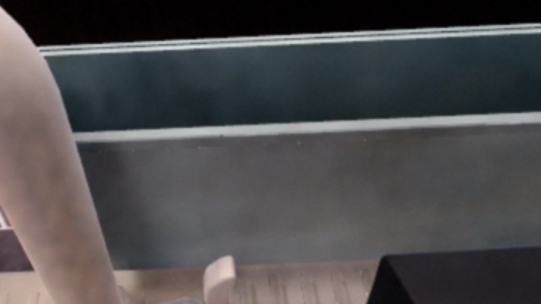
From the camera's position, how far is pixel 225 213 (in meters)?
0.21

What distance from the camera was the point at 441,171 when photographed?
198 mm

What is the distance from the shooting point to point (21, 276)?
290mm

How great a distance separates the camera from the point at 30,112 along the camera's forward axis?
0.11m

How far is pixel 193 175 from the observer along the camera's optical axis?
0.18 m

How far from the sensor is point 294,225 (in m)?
0.23

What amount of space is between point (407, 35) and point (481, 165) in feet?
0.18

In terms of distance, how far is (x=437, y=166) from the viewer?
19.5 cm

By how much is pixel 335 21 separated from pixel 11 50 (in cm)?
29.1

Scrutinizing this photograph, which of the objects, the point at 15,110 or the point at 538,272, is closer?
the point at 538,272

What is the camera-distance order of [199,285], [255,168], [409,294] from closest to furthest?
[409,294]
[255,168]
[199,285]

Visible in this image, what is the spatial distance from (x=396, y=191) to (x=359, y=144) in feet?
0.14

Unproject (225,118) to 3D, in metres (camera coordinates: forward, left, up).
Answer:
(0.214, 0.020, 0.015)

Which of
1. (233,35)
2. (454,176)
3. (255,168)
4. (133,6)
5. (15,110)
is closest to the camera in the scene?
(15,110)

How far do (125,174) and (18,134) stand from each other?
0.07 m

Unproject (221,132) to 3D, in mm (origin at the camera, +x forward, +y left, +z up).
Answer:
(159, 16, 6)

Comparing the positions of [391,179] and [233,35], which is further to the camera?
[233,35]

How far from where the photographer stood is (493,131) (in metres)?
0.17

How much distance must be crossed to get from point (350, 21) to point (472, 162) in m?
0.20

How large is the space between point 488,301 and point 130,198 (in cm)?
16.1

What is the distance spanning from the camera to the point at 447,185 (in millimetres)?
208

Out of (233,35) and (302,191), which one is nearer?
(302,191)

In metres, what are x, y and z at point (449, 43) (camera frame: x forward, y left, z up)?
(0.200, -0.068, 0.042)
